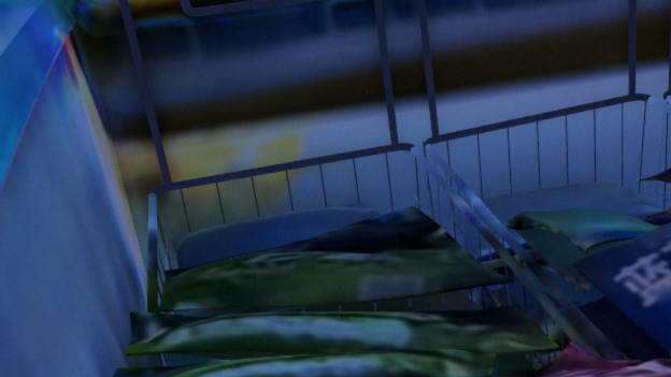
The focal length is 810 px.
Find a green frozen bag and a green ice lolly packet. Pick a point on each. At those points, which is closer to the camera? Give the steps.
Green frozen bag: at (365, 247), depth ≈ 43.3 cm
Green ice lolly packet: at (396, 331), depth ≈ 35.5 cm
Depths: 35.5 < 43.3
Answer: green ice lolly packet
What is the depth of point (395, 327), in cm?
35.8
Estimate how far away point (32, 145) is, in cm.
29.4
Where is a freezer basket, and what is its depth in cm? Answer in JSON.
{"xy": [152, 301], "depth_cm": 40.4}
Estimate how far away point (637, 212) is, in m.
0.565
